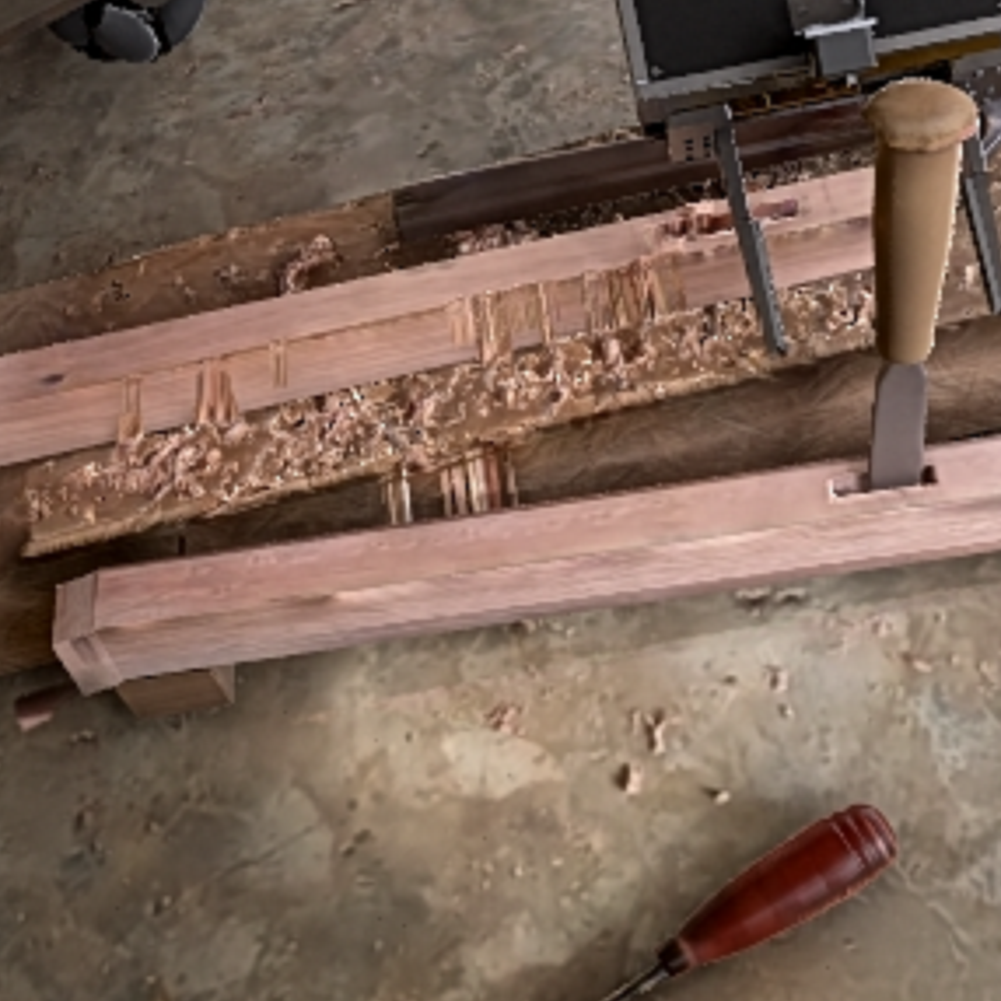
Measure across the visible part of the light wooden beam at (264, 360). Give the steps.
Actual size ≈ 4.9 cm
Edge pixels: (252, 301), (274, 405)
Apparent size = sqrt((274 - 252)^2 + (405 - 301)^2) = 106 px
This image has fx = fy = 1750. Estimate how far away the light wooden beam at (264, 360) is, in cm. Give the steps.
Distance from the camera = focal length * actual size / apparent size = 1750 * 4.9 / 106 = 80.9 cm
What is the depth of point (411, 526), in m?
0.772
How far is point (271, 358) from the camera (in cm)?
78.1
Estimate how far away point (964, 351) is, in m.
0.795
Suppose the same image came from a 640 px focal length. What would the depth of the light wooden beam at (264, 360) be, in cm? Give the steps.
Distance from the camera = focal length * actual size / apparent size = 640 * 4.9 / 106 = 29.6 cm
